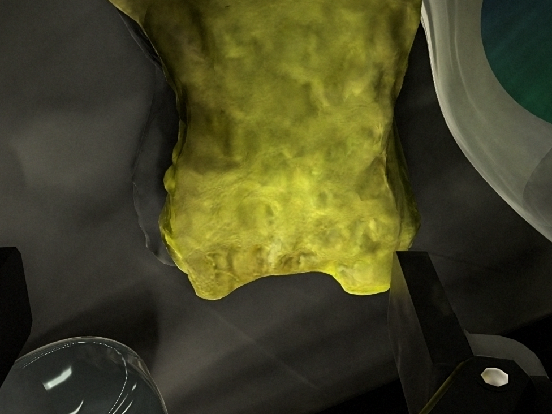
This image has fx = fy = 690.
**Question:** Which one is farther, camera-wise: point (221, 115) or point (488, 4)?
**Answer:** point (221, 115)

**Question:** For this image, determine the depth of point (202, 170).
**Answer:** approx. 145 millimetres

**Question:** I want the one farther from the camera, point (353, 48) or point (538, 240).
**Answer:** point (538, 240)

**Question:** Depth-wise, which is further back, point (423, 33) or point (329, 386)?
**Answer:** point (329, 386)

